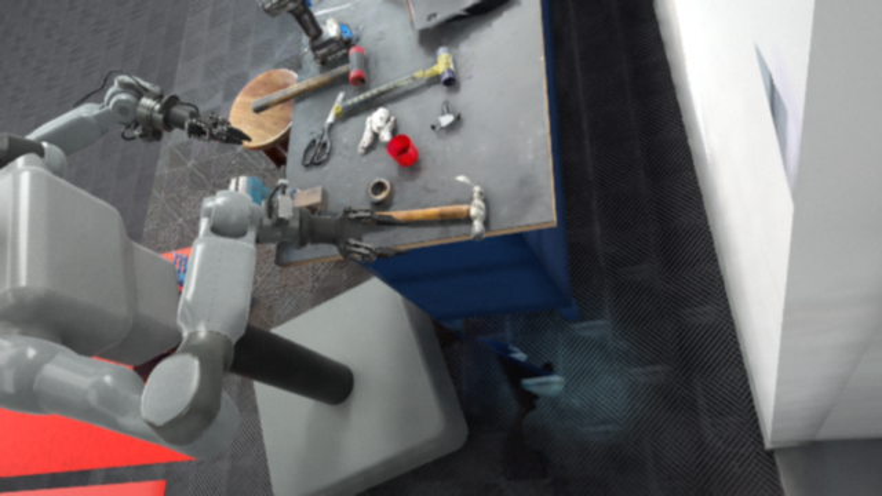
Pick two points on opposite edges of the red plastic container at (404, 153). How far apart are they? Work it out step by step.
Actual size ~ 7.2 cm
Endpoints: (392, 137), (412, 163)
Size in the image = sqrt((412 - 392)**2 + (163 - 137)**2) = 33 px
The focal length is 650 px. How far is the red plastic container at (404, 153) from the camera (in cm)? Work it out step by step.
Distance from the camera = focal length * actual size / size in the image = 650 * 7.2 / 33 = 141.8 cm
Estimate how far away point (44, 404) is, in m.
0.924
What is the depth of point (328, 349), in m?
2.055
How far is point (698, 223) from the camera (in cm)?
199.6
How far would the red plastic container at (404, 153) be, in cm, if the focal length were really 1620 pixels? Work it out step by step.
Distance from the camera = focal length * actual size / size in the image = 1620 * 7.2 / 33 = 353.5 cm
